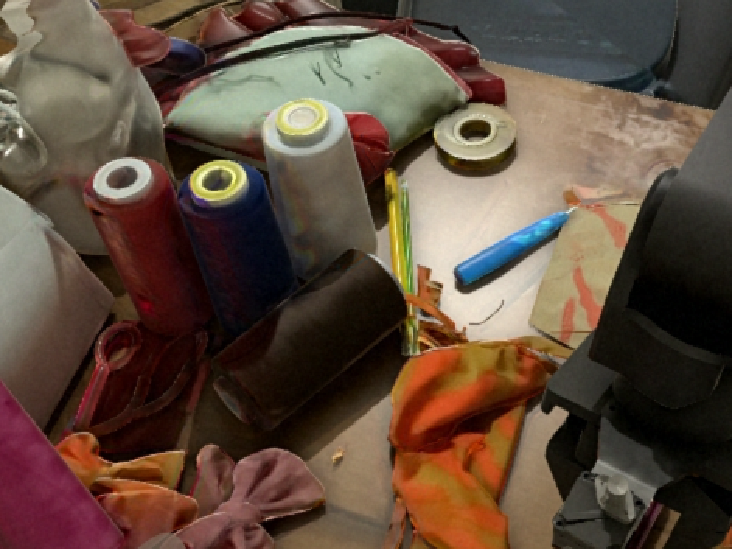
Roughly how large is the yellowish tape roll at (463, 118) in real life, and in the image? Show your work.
Actual size ≈ 5.8 cm
Edges: (433, 136), (517, 136)
Apparent size = 517 - 433 = 84 px
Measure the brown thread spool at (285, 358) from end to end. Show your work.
Actual size ≈ 11.7 cm
Edges: (226, 406), (392, 272)
Apparent size = sqrt((392 - 226)^2 + (406 - 272)^2) = 213 px
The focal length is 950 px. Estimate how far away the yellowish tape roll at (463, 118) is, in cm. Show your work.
Depth = focal length * actual size / apparent size = 950 * 5.8 / 84 = 65.6 cm
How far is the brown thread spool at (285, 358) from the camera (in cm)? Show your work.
Depth = focal length * actual size / apparent size = 950 * 11.7 / 213 = 52.2 cm
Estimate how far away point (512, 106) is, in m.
0.684
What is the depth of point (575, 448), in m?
0.421
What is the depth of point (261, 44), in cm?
67.6
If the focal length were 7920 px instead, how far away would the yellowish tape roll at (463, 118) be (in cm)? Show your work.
Depth = focal length * actual size / apparent size = 7920 * 5.8 / 84 = 546.9 cm
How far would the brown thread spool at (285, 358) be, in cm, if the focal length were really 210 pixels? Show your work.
Depth = focal length * actual size / apparent size = 210 * 11.7 / 213 = 11.5 cm
